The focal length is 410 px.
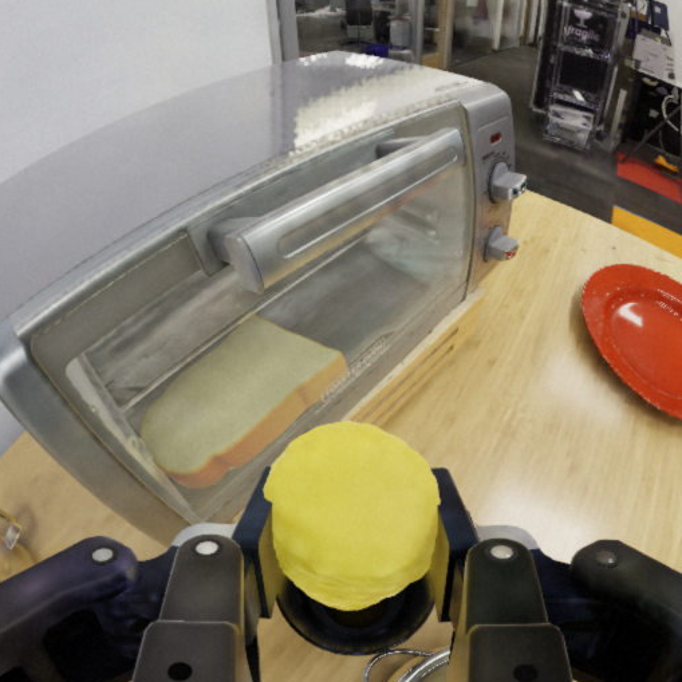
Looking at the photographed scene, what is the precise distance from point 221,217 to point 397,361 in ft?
0.630

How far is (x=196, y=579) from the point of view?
0.178 ft

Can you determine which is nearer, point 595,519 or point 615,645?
point 615,645

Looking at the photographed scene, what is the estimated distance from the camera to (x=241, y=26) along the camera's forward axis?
0.422 metres

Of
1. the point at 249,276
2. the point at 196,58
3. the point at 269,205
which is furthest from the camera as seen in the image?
the point at 196,58

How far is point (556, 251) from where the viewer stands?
0.527 meters

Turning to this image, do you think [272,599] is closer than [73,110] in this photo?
Yes

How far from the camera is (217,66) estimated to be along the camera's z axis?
0.428 meters

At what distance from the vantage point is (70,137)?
1.052ft

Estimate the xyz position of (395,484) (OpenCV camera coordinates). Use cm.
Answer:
(1.2, 3.1, 8.4)

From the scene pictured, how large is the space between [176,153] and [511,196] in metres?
0.240

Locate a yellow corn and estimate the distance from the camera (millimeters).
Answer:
[363, 547], 76 millimeters

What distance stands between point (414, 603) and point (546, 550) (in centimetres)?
15.6

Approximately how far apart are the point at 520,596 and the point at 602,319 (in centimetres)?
46.8

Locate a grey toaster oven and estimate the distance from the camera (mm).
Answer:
(131, 252), 140 mm

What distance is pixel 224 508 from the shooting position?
0.228 m

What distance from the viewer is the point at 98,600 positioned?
0.049 metres

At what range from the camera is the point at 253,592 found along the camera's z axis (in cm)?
6.8

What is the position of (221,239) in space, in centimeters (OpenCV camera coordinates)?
(-4.4, -3.7, 14.5)
